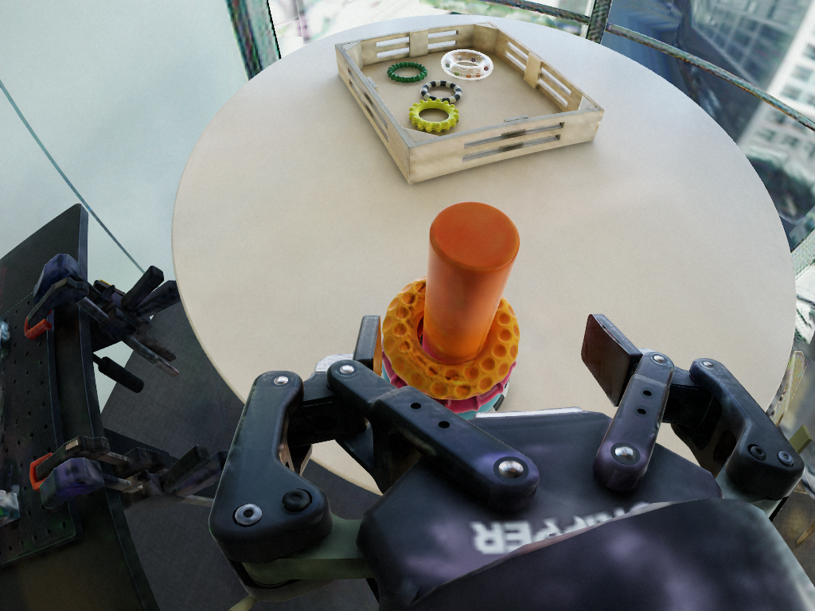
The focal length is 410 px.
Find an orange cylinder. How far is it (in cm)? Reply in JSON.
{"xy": [464, 243], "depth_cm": 16.7}
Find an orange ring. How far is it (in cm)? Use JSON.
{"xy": [406, 319], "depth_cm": 25.3}
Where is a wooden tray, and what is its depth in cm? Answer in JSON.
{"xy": [489, 121], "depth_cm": 50.3}
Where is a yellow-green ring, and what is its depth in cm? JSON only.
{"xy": [444, 106], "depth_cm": 50.5}
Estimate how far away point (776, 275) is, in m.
0.391
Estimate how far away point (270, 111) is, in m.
0.533
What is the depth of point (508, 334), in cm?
24.7
